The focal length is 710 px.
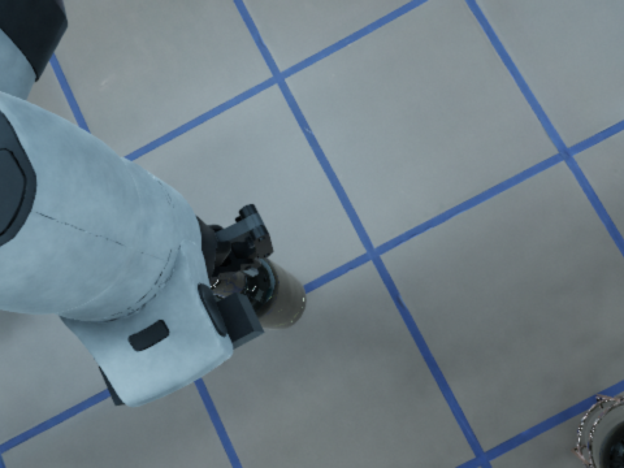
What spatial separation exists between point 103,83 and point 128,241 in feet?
2.05

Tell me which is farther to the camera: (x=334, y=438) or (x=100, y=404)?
(x=100, y=404)

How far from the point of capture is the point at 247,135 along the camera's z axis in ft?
2.78

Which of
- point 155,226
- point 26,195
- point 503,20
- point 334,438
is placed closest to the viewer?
point 26,195

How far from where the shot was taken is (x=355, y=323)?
0.78 meters

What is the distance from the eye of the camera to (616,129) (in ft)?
2.52

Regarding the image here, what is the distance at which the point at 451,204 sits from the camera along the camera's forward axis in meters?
0.79

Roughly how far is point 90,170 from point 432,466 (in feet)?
1.86

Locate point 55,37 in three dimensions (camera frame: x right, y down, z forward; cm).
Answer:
(-12.8, -9.9, 36.4)

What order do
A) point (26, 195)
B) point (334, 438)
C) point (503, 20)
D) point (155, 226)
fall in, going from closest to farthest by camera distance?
point (26, 195) → point (155, 226) → point (334, 438) → point (503, 20)

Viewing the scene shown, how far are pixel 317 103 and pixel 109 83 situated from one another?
262mm

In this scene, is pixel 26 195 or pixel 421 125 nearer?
pixel 26 195

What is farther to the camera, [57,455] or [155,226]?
[57,455]

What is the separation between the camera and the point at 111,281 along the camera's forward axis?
1.072ft

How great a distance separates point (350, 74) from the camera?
2.745 ft

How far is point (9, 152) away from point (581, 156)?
655 millimetres

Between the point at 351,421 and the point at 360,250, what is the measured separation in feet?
0.61

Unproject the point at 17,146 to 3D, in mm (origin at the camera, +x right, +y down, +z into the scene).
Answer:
(-105, -31, 260)

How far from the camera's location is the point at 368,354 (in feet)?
2.54

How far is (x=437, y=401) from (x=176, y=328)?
0.44m

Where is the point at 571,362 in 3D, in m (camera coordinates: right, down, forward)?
(0.272, 0.134, 0.735)

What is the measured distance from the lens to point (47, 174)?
267 millimetres

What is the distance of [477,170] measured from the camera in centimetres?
78.9
